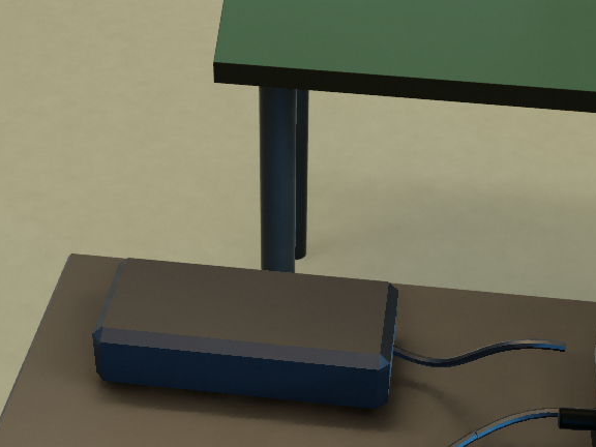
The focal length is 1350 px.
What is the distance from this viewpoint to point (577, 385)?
65.0 centimetres

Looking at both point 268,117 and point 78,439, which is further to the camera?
point 268,117

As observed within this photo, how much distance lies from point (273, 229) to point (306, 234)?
66.9 cm

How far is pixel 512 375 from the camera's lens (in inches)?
25.81

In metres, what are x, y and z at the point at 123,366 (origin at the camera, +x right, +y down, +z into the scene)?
(-0.082, 0.068, 0.635)

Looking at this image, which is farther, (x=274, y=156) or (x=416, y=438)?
(x=274, y=156)

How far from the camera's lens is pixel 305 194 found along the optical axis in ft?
5.957

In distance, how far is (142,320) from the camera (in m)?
0.632

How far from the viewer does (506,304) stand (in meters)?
0.697

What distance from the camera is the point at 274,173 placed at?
1.160 metres

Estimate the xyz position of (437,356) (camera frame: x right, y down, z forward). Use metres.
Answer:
(0.069, 0.065, 0.665)

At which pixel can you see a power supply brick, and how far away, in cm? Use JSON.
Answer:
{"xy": [179, 311], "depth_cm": 63.7}

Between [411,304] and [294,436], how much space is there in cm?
11.0

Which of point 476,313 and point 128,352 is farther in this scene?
point 476,313

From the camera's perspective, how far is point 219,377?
2.069ft

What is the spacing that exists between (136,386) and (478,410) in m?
0.163

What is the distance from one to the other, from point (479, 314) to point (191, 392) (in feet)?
0.508

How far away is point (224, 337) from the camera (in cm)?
62.3
